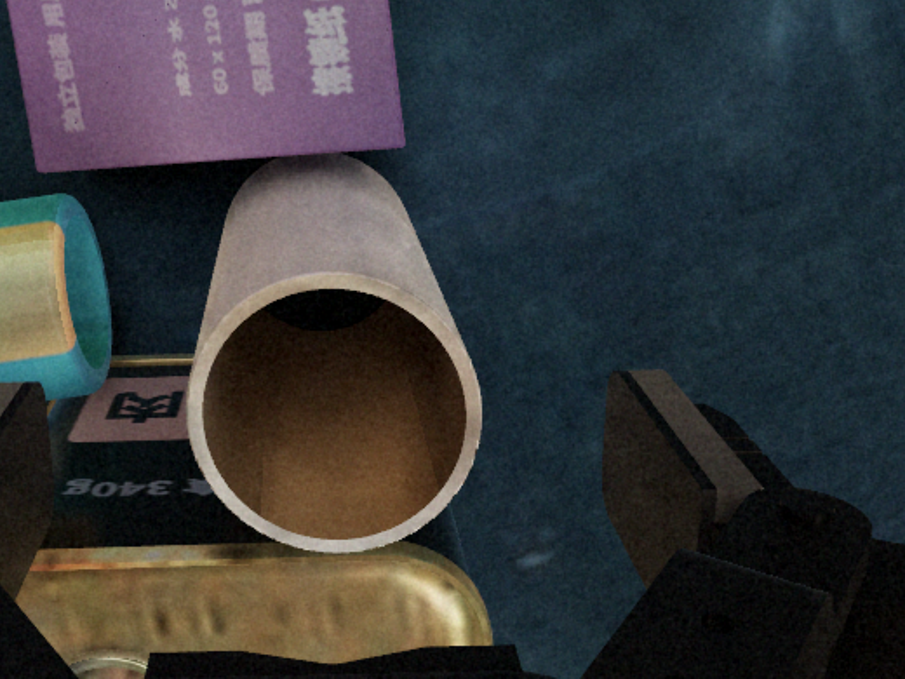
Give the depth of the white cardboard tube at x=361, y=423 relative to the camera. Report lengths in mm. Digits only.
207

Determine the physical width of the white cardboard tube at x=361, y=423. Report lengths in mm. Digits only.
43

